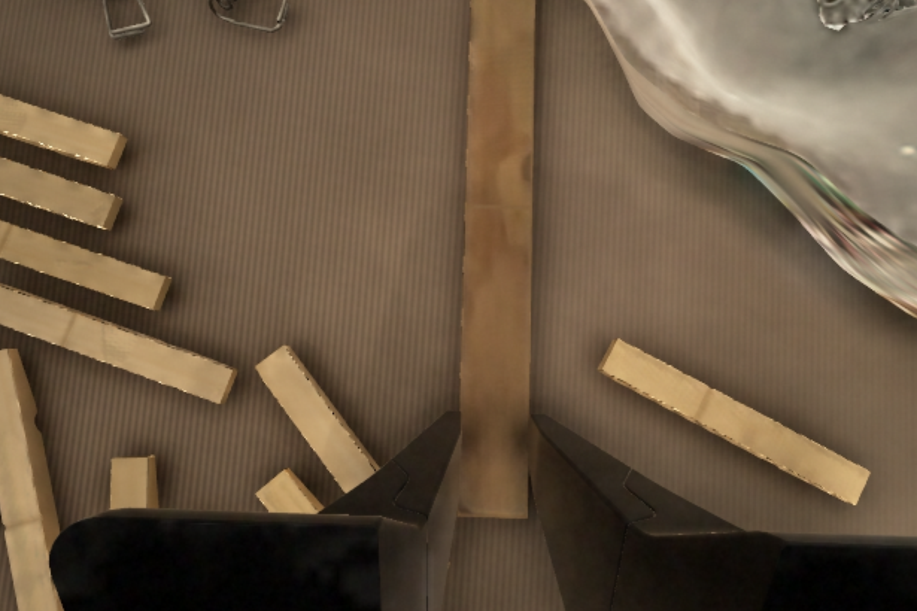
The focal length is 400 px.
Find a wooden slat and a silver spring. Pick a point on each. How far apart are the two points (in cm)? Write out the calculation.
Wooden slat: at (506, 361), depth ≈ 10.9 cm
Silver spring: at (285, 2), depth ≈ 11.8 cm
Offset in the image plane ≈ 12.3 cm
Depth offset = 11.8 - 10.9 = 0.9 cm
Distance = √(offset in the image plane² + depth offset²) = √(12.3² + 0.9²) = 12.3 cm
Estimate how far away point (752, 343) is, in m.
0.11
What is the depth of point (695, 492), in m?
0.11
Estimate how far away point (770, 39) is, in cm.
10.8
